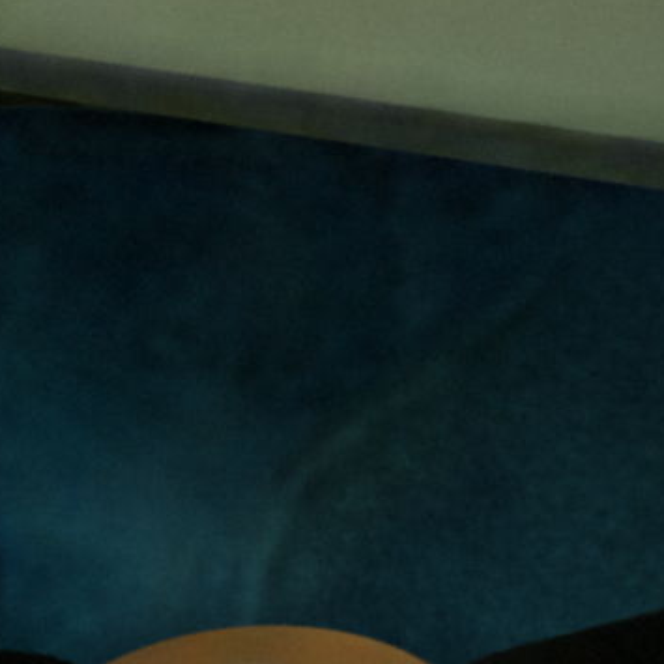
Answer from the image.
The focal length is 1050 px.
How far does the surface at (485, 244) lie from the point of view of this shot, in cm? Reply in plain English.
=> Estimated at 10.2 centimeters.
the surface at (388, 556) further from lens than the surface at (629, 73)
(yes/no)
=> yes
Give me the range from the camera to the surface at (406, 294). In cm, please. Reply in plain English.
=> 10.7 centimeters.
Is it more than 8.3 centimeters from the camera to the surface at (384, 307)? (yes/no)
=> yes
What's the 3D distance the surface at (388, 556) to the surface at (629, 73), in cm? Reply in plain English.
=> Estimated: 7.9 centimeters.
